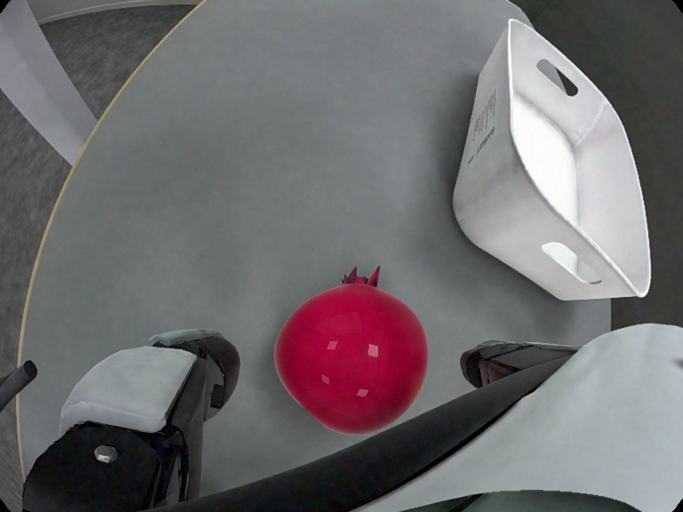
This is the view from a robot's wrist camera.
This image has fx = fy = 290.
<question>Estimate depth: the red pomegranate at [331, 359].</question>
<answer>10.7 centimetres</answer>
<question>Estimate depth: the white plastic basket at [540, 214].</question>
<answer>14.0 centimetres</answer>
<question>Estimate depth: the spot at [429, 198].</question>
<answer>22.0 centimetres</answer>
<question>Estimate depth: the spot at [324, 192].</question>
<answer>20.1 centimetres</answer>
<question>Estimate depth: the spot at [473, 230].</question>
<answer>20.1 centimetres</answer>
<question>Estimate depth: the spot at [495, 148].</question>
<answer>15.3 centimetres</answer>
